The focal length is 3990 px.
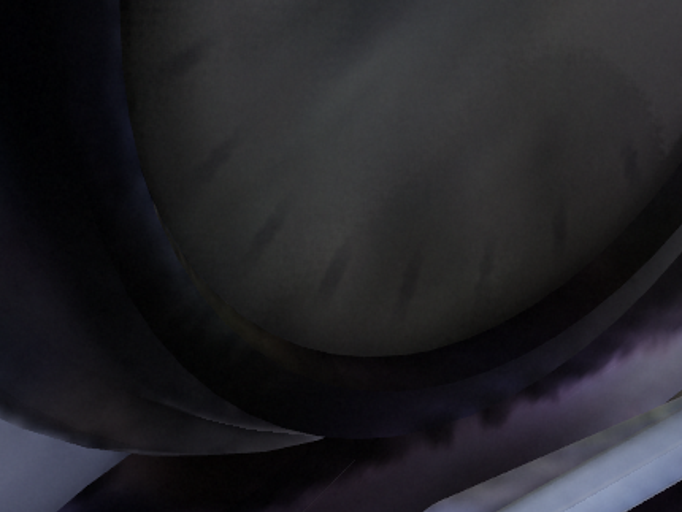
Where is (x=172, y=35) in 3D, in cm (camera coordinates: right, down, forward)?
(-1.7, -2.2, 40.6)

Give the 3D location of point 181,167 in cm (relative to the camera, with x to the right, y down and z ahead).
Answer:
(-1.6, -0.9, 41.2)

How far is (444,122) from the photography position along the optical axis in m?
0.441

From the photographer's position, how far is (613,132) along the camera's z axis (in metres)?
0.467

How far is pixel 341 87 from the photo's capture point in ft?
1.400

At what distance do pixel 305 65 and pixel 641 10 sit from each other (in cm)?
5.7

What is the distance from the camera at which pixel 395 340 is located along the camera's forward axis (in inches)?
17.68

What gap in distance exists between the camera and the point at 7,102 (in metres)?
0.398

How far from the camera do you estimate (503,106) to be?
0.449m

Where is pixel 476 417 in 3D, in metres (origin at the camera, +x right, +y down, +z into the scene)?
(0.017, 0.020, 0.502)

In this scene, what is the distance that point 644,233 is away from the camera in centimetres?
47.8

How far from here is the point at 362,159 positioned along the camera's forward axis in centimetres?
43.3

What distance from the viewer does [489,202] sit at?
0.453m
